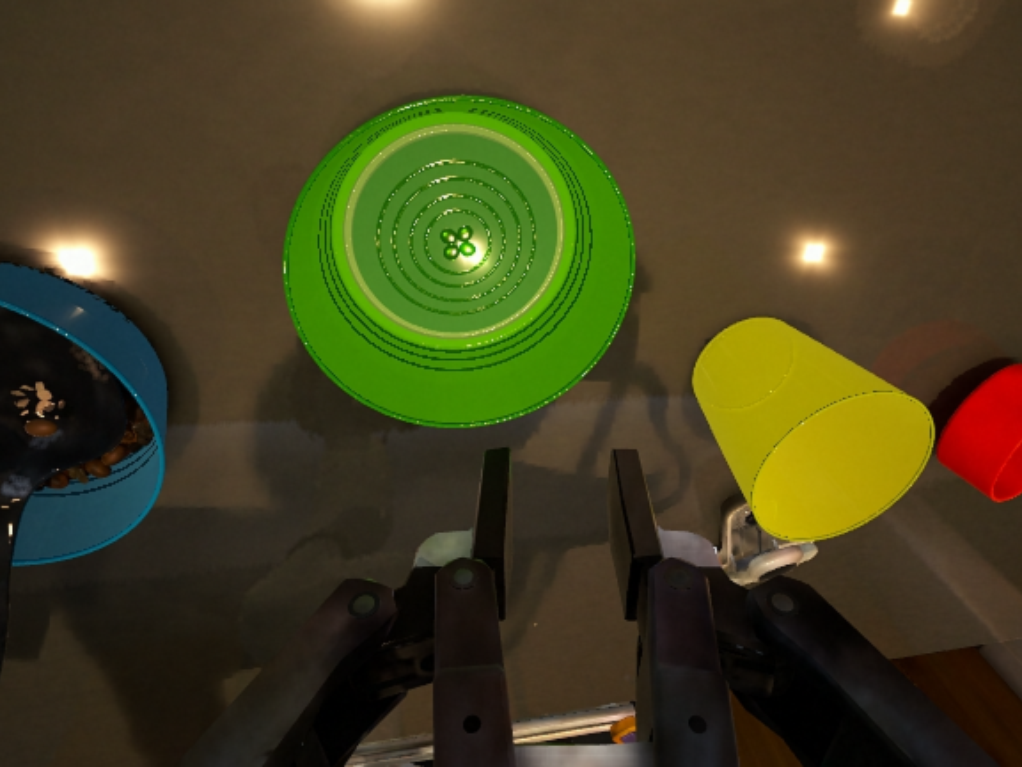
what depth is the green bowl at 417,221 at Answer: It's about 0.232 m away.
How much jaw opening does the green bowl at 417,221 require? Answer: About 0.120 m.
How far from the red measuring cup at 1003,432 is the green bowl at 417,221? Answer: I get 0.311 m.
